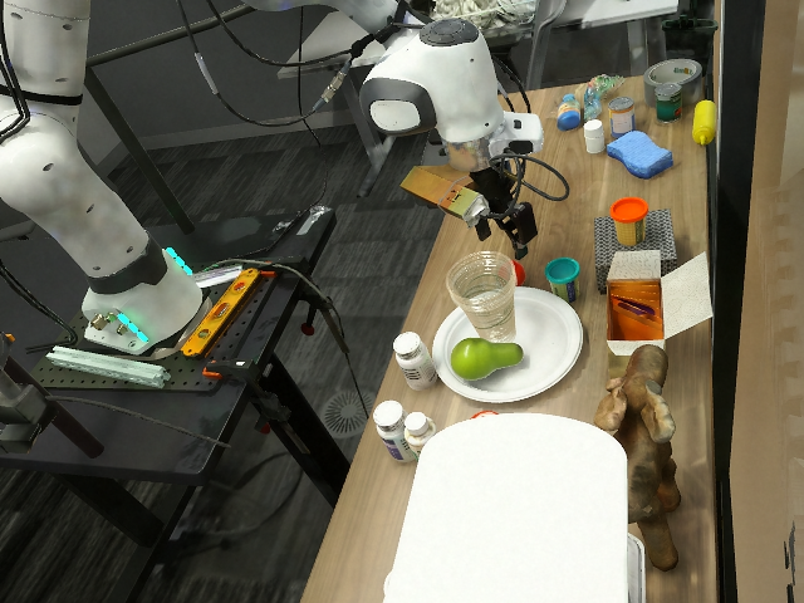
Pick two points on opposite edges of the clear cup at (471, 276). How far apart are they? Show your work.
Actual size ≈ 9.3 cm
Edges: (446, 276), (513, 276)
Size in pixels = 513 − 446 = 67 px
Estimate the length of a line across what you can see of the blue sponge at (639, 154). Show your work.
Actual size ≈ 7.4 cm
Edges: (628, 171), (651, 139)
Size in pixels = √((651 − 628)² + (171 − 139)²) = 39 px
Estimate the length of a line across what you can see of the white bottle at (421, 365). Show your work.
Actual size ≈ 4.6 cm
Edges: (403, 374), (432, 361)
Size in pixels = √((432 − 403)² + (374 − 361)²) = 32 px
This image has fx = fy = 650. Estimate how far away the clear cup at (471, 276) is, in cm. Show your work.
Distance from the camera = focal length × actual size / size in pixels = 650 × 9.3 / 67 = 90.2 cm
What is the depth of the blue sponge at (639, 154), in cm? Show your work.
Distance from the camera = focal length × actual size / size in pixels = 650 × 7.4 / 39 = 123.3 cm
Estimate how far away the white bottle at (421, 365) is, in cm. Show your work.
Distance from the camera = focal length × actual size / size in pixels = 650 × 4.6 / 32 = 93.4 cm
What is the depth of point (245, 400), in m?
1.002
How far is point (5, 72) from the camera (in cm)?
79.6
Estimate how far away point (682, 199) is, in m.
1.078
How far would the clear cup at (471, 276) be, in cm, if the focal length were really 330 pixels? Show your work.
Distance from the camera = focal length × actual size / size in pixels = 330 × 9.3 / 67 = 45.8 cm
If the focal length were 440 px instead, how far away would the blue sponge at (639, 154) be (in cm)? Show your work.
Distance from the camera = focal length × actual size / size in pixels = 440 × 7.4 / 39 = 83.5 cm
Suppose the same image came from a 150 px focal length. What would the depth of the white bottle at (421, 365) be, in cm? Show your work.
Distance from the camera = focal length × actual size / size in pixels = 150 × 4.6 / 32 = 21.6 cm
